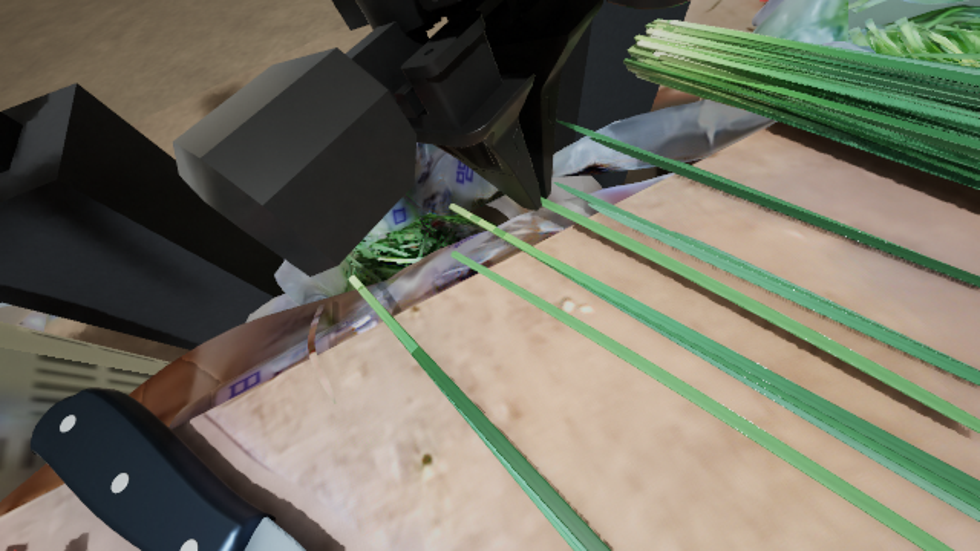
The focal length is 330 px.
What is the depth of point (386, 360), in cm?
15.0
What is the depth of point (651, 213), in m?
0.168
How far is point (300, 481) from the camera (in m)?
0.132
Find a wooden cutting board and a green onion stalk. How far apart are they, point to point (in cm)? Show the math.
Wooden cutting board: at (607, 418), depth ≈ 12.9 cm
Green onion stalk: at (761, 378), depth ≈ 12.7 cm
Gap in the image plane ≈ 6.2 cm
Depth gap = 12.9 - 12.7 = 0.2 cm
Straight-line distance = √(gap in the image plane² + depth gap²) = √(6.2² + 0.2²) = 6.2 cm
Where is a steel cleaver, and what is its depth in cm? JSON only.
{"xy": [158, 476], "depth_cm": 12.2}
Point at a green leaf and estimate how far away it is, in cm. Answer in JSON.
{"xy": [619, 239], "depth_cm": 14.9}
